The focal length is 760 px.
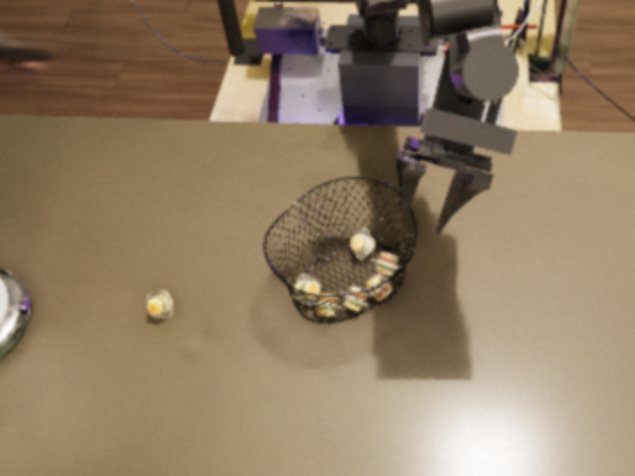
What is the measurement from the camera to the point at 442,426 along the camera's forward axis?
88.9cm

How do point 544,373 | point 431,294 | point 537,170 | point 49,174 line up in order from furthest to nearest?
point 49,174
point 537,170
point 431,294
point 544,373

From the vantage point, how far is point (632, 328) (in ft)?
3.085

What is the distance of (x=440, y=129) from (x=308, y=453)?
409 millimetres

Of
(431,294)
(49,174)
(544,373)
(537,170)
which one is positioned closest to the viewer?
(544,373)

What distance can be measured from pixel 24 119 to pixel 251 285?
548 millimetres

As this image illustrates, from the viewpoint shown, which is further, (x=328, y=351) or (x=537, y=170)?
(x=537, y=170)

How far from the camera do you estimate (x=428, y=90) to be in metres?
1.500

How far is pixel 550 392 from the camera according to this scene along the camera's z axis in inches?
35.44

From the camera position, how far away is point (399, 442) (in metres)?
0.883

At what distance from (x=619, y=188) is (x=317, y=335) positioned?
19.24 inches

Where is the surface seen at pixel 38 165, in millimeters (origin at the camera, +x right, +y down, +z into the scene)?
(-442, -115, 1231)

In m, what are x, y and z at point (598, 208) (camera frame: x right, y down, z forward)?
(0.399, -0.042, 1.061)

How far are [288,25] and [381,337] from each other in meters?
0.723

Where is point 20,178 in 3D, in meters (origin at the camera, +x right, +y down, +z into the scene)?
(-0.465, -0.094, 1.218)

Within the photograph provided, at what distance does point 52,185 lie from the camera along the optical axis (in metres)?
1.201

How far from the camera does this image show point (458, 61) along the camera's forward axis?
29.82 inches

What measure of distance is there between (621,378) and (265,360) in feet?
1.437

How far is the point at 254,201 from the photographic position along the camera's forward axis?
113.7 cm

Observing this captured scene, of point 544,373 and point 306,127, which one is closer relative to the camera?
point 544,373

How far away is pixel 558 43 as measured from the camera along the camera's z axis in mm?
1455

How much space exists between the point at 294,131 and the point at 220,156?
0.404 feet

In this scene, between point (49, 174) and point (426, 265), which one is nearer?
point (426, 265)
